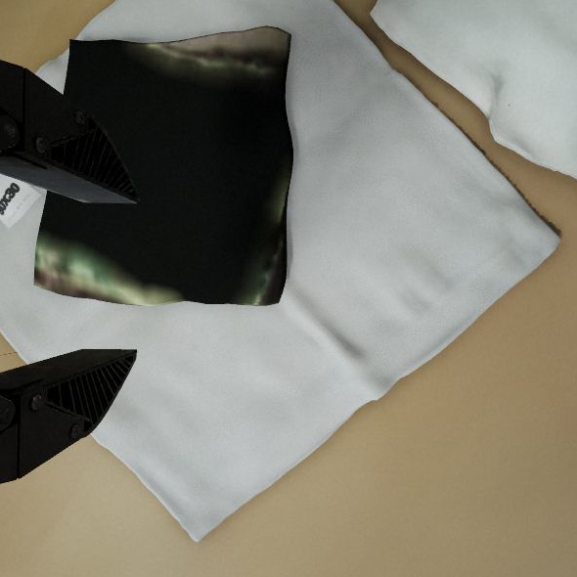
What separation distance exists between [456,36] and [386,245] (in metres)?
0.134

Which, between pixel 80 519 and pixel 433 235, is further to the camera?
pixel 80 519

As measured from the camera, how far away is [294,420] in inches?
9.86

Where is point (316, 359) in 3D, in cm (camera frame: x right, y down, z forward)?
(1.8, 4.6, 25.2)

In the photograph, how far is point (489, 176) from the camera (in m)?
0.242

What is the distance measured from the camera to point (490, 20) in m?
0.229

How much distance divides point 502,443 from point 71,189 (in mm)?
277

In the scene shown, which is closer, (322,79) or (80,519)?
(322,79)

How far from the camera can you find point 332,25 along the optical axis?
24.6 centimetres

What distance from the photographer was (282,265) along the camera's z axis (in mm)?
245

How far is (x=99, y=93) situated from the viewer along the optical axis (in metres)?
0.247

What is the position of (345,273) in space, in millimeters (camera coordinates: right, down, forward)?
(37, -10, 251)

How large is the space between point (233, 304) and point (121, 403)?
0.098 meters

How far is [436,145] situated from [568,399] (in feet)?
0.595

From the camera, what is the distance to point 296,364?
0.253m

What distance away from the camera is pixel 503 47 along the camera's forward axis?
23.0 centimetres

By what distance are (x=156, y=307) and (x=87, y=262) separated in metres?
0.051

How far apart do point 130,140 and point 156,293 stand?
0.098 metres

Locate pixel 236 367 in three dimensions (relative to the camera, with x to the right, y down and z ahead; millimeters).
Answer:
(-34, 51, 256)

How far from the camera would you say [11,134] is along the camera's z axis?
0.345 ft
